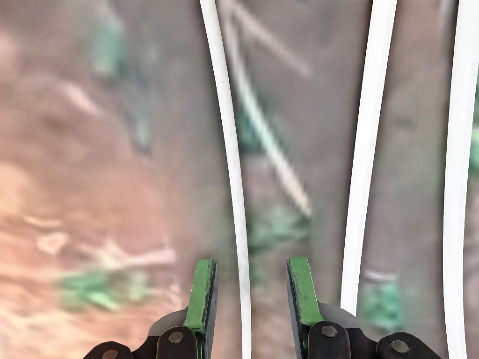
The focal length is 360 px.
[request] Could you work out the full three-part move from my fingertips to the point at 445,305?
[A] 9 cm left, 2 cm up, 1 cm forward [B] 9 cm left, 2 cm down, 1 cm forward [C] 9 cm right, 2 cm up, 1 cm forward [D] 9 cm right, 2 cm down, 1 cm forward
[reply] D
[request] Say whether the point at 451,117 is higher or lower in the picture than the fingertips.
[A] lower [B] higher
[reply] B
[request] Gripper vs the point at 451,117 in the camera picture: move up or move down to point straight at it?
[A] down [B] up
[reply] B
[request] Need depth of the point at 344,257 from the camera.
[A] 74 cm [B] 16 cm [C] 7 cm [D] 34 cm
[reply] B
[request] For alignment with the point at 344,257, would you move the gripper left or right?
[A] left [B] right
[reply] B
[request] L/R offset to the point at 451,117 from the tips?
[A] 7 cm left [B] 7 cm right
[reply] B
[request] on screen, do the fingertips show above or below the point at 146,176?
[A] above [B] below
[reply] B
